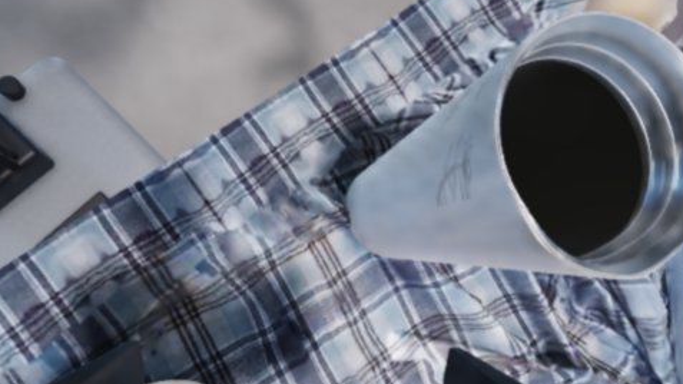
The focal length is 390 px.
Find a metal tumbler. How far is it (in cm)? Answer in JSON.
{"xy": [497, 176], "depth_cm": 11.7}
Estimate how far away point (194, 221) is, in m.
0.256
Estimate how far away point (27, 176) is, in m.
0.699
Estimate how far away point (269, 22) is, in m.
1.101
